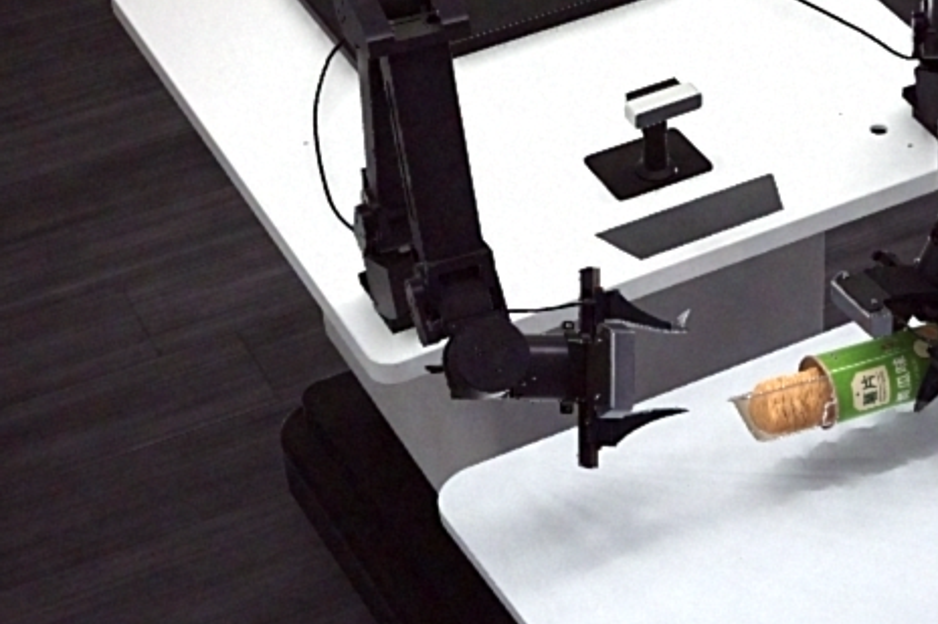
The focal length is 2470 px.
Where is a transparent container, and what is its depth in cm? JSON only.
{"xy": [785, 410], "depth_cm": 216.0}
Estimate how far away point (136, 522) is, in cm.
326.1
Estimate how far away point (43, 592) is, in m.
3.160
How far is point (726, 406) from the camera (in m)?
2.324
